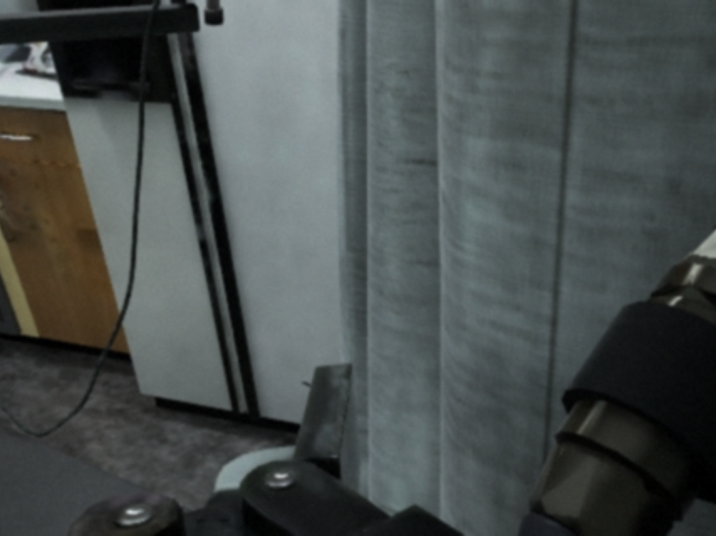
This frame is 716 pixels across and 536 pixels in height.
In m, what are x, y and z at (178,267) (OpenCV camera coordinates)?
(-0.428, -0.002, 1.977)

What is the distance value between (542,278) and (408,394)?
27.4 cm

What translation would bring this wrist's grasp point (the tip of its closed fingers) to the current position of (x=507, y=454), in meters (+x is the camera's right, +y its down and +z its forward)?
(-0.010, 0.019, 0.006)

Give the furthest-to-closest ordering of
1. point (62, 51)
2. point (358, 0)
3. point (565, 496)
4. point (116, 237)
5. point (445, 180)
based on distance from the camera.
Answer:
point (116, 237)
point (62, 51)
point (358, 0)
point (445, 180)
point (565, 496)

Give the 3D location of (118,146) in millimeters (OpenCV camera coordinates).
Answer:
(-534, -271, 1851)

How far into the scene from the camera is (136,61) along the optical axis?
1700 mm

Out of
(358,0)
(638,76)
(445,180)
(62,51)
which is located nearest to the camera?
(638,76)

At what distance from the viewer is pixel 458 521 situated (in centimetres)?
19.5

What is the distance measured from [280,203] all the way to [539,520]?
1.709 m

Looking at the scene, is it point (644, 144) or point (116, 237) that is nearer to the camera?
point (644, 144)

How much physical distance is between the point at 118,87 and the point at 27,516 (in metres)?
1.187

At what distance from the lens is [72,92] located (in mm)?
1804

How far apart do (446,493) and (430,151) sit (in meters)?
0.193

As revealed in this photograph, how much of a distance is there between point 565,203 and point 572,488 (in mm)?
76

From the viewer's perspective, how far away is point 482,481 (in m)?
0.182

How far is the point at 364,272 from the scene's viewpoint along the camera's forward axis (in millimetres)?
471

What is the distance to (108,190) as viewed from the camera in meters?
1.930

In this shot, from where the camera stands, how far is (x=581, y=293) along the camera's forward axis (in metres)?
0.150

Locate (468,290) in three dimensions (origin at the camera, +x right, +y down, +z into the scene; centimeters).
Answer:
(2.3, 0.5, 16.7)

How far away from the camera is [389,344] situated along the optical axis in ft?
1.358

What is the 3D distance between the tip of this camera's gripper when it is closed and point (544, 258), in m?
0.029

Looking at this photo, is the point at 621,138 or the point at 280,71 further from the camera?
the point at 280,71

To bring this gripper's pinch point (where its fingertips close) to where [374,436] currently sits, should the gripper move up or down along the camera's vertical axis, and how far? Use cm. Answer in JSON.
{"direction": "down", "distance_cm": 7.1}

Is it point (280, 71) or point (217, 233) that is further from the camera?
point (217, 233)

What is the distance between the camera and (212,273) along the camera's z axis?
1941mm

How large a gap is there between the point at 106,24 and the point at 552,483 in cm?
71.3

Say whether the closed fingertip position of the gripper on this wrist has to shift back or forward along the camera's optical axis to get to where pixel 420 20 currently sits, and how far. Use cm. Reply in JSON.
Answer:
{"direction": "forward", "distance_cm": 17.2}
